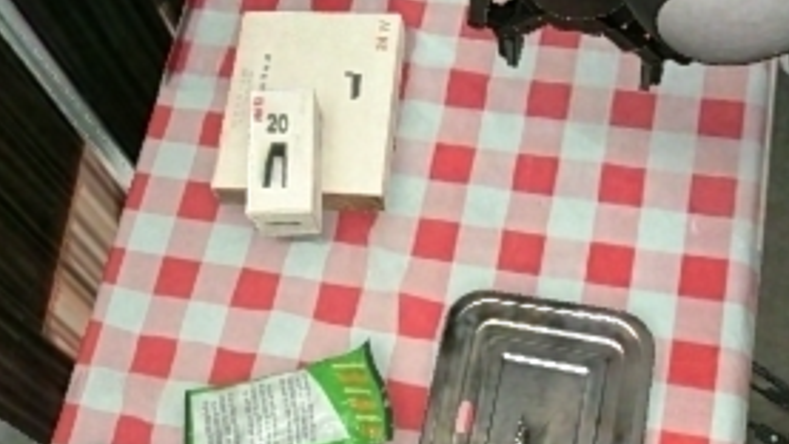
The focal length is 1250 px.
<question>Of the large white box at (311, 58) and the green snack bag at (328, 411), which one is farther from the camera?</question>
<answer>the large white box</answer>
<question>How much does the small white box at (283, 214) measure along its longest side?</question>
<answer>13.6 centimetres</answer>
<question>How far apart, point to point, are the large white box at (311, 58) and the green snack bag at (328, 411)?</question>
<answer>35.6 centimetres</answer>
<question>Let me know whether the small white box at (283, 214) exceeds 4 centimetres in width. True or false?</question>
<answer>true</answer>
